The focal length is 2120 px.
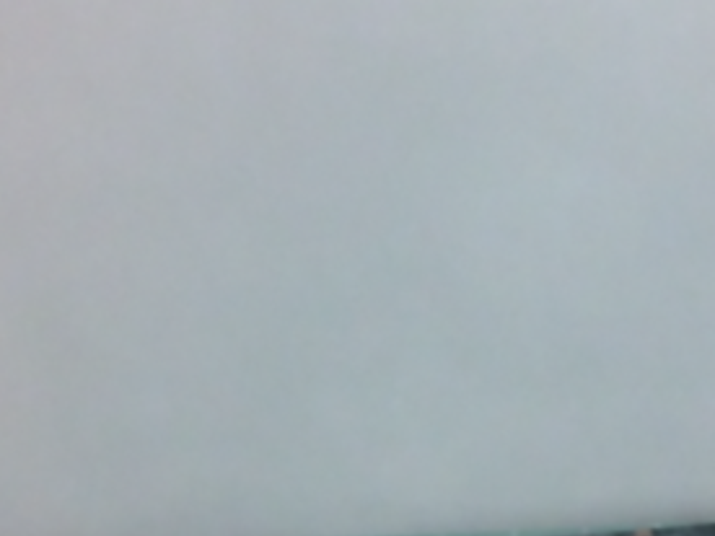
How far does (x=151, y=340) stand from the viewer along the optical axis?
1321 mm

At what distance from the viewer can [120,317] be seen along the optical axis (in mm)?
1314

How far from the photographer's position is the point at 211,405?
134.1cm

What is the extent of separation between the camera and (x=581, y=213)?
1266mm

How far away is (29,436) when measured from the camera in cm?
135.9

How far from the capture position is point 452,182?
1261 mm

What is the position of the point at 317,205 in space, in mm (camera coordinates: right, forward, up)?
(-24, 1272, 37)

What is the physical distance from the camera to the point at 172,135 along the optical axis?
1.255m

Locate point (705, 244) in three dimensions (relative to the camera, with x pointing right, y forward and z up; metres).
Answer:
(0.210, 1.272, 0.014)

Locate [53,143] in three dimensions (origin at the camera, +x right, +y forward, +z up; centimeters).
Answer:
(-17.9, 126.2, 7.3)

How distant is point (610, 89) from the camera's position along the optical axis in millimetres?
1228

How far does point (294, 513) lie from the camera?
54.23 inches
